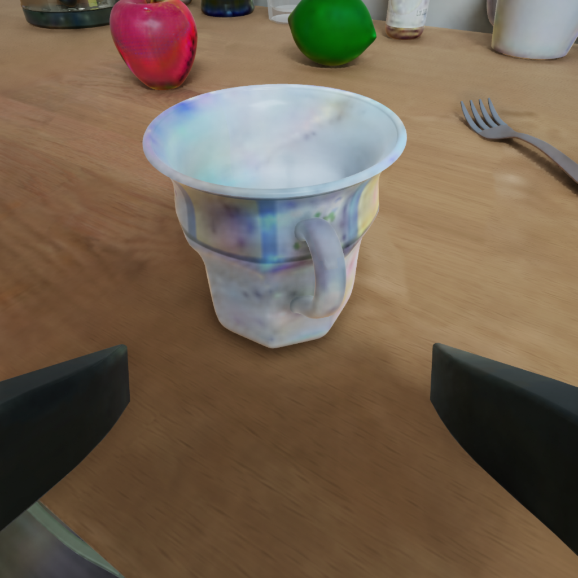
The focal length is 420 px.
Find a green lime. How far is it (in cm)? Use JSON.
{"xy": [333, 40], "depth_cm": 40.7}
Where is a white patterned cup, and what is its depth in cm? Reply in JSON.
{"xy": [281, 179], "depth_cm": 18.4}
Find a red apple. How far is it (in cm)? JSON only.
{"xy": [160, 64], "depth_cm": 36.5}
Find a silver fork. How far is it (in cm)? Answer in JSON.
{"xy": [494, 131], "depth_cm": 31.9}
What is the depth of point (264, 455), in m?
0.140
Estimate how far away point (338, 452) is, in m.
0.140
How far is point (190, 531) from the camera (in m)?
0.123
